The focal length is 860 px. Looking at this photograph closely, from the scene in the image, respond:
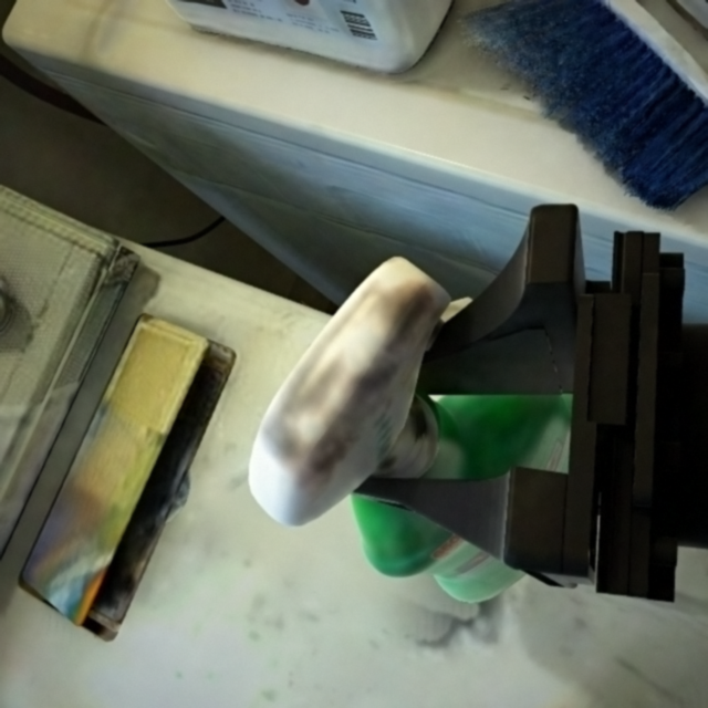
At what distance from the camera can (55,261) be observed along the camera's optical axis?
2.027 feet

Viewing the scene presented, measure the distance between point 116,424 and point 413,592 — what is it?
0.25 m

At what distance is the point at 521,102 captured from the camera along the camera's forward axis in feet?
1.66

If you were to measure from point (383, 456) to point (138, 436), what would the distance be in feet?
1.30

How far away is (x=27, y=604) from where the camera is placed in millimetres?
641

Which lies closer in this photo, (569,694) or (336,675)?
(569,694)

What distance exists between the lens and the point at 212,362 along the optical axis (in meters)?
0.64

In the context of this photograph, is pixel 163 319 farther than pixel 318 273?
No

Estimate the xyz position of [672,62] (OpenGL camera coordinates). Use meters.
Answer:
(0.164, 0.150, -0.443)

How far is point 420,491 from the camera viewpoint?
0.24 metres

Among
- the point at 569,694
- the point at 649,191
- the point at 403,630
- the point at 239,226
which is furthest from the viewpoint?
the point at 239,226

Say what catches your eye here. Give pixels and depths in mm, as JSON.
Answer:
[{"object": "yellow rectangular block", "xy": [127, 404], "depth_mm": 635}]

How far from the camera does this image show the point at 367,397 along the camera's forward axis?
23.2 cm

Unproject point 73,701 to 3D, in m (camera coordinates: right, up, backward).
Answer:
(-0.199, -0.247, -0.612)

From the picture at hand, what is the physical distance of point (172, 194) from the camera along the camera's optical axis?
1.32 meters

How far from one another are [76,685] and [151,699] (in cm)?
6.2

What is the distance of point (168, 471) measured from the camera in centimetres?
62.7

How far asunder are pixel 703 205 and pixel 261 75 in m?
0.30
